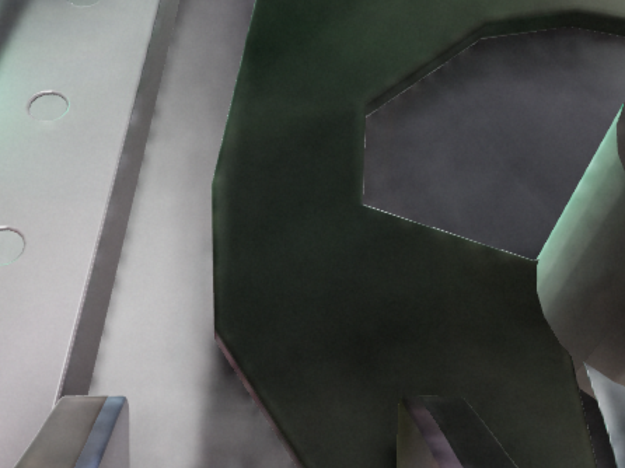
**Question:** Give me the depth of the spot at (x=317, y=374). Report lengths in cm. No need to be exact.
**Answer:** 11

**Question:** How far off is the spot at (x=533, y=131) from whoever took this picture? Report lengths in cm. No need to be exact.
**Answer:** 15

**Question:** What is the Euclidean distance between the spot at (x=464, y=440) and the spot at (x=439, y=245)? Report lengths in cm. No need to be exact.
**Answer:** 5

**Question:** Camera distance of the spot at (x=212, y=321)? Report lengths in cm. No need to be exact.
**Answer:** 12

